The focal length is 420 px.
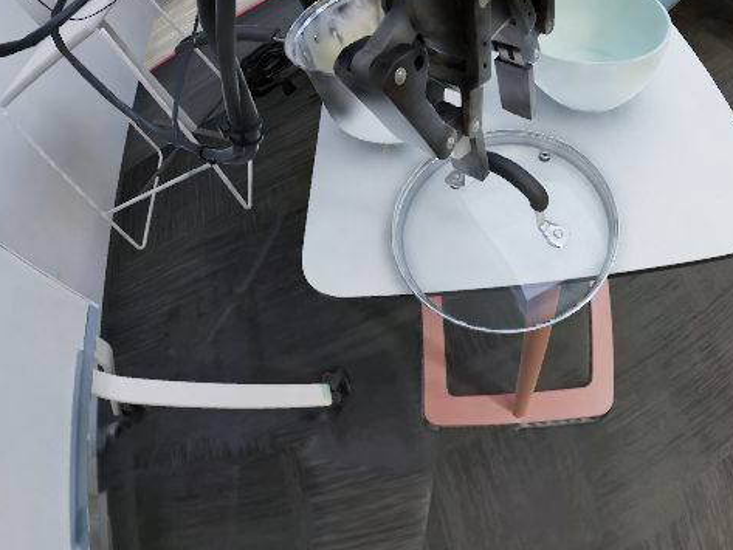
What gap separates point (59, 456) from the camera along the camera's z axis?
1.504ft

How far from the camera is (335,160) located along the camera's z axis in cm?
37.4

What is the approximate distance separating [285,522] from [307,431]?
223 mm

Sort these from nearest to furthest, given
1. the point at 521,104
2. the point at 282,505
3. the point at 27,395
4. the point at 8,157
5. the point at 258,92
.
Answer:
1. the point at 521,104
2. the point at 27,395
3. the point at 282,505
4. the point at 8,157
5. the point at 258,92

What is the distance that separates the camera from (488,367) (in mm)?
852

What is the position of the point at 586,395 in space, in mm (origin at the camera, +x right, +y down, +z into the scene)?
(450, 251, 747)

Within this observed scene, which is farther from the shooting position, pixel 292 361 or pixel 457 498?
pixel 292 361

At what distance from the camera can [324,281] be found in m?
0.318

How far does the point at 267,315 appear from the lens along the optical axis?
3.550ft

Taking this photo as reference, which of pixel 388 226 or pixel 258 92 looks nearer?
pixel 388 226

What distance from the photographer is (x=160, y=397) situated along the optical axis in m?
0.655

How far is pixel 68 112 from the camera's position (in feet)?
4.658

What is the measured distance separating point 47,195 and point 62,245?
0.674ft

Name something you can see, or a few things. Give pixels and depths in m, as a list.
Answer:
- glass pot lid (558, 216): 0.251 m

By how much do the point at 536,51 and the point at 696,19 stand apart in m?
1.653

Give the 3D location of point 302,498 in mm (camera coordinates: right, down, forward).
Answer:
(-117, 501, 833)

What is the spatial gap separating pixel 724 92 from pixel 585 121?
3.892 ft

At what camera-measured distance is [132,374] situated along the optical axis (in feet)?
3.695
